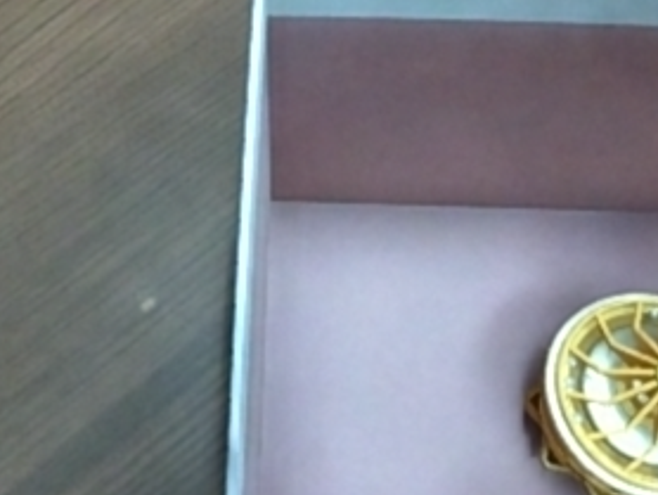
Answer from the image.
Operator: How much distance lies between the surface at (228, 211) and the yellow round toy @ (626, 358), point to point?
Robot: 4.5 in
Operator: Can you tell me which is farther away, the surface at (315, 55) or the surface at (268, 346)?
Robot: the surface at (268, 346)
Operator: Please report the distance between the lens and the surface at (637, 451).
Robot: 8.0 in
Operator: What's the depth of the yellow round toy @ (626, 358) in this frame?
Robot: 8.2 in
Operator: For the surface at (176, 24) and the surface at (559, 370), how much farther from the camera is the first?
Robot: 2.9 in
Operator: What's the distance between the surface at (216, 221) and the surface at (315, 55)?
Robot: 2.8 in
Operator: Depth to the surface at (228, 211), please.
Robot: 10.0 in
